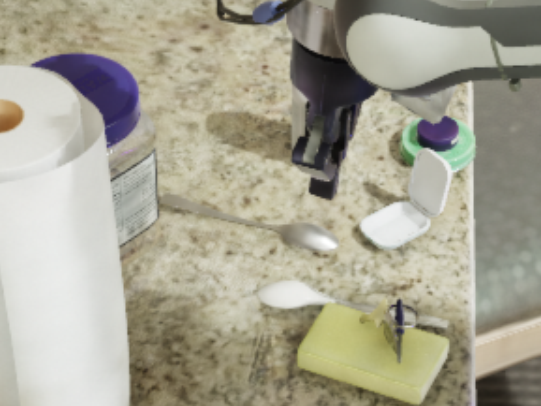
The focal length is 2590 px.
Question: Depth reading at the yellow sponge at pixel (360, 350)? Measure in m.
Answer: About 2.21 m.

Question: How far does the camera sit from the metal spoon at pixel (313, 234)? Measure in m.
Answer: About 2.34 m.

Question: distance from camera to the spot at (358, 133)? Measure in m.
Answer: About 2.46 m.

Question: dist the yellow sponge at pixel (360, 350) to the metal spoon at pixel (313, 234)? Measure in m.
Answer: About 0.16 m.

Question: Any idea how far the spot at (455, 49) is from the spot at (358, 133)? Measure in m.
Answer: About 0.65 m.

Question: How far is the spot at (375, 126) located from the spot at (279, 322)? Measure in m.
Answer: About 0.28 m.

